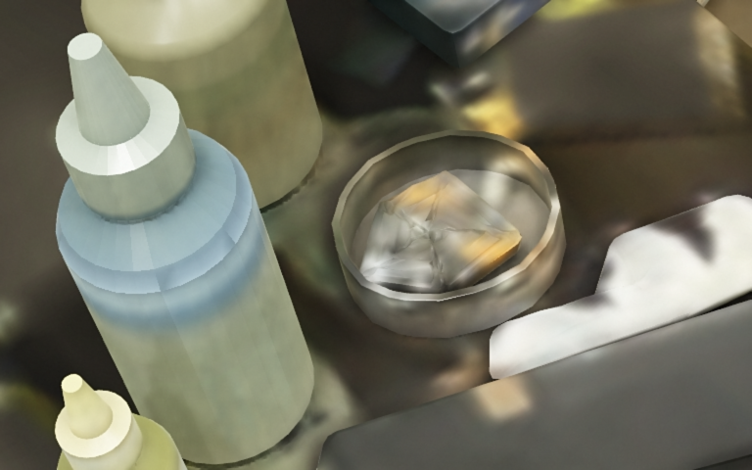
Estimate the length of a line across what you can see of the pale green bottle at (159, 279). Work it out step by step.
Physical size ≈ 6.4 cm
Edge pixels: (88, 307), (269, 236)
Apparent size = √((269 − 88)² + (307 − 236)²) = 194 px
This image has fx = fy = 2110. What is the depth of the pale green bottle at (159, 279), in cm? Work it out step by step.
Depth = focal length × physical size / apparent size = 2110 × 6.4 / 194 = 69.6 cm
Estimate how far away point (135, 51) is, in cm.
75.1
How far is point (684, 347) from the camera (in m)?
0.731
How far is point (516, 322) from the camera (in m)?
0.761
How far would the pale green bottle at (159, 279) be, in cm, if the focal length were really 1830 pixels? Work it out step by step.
Depth = focal length × physical size / apparent size = 1830 × 6.4 / 194 = 60.4 cm
